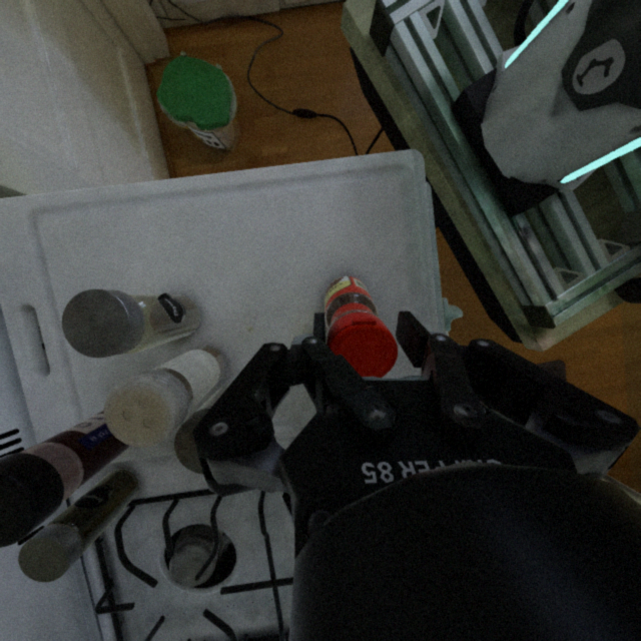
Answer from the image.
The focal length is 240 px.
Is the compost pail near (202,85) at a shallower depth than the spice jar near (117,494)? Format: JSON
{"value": false}
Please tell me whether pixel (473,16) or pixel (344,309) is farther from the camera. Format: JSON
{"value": "pixel (473,16)"}
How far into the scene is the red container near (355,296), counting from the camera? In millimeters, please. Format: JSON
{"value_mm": 187}
